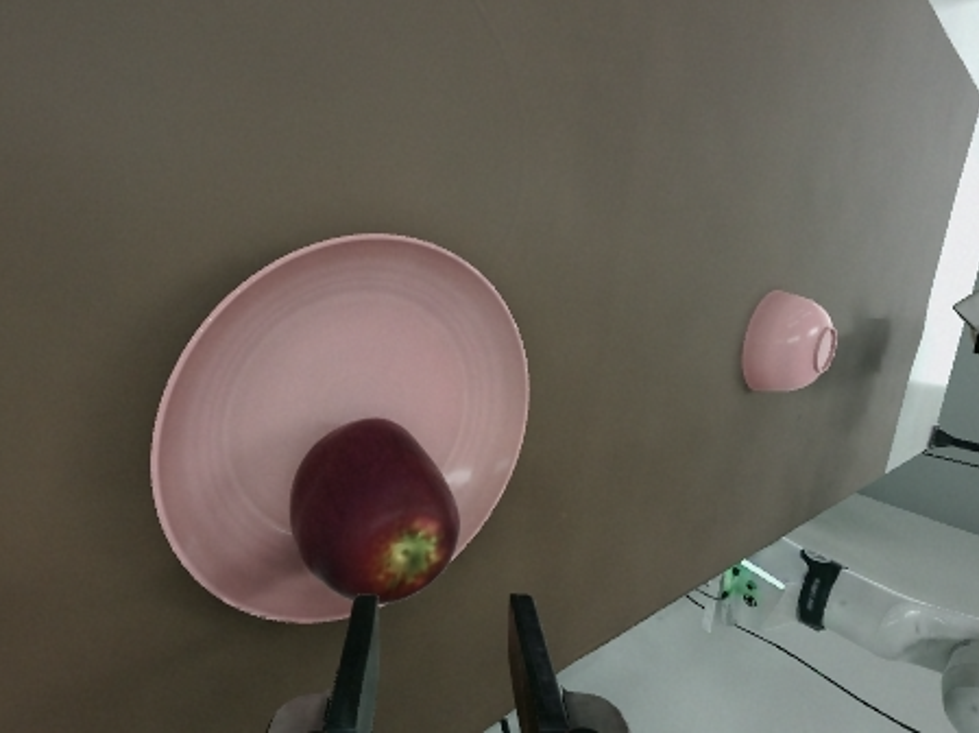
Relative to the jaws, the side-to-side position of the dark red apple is 26 millimeters to the left.
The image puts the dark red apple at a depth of 167 millimeters.
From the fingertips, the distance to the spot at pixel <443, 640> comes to 234 millimeters.
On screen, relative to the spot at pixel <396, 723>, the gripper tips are higher.
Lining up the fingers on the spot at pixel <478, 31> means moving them 21 millimeters to the right and 228 millimeters up.
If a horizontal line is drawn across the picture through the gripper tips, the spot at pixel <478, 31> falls above it.
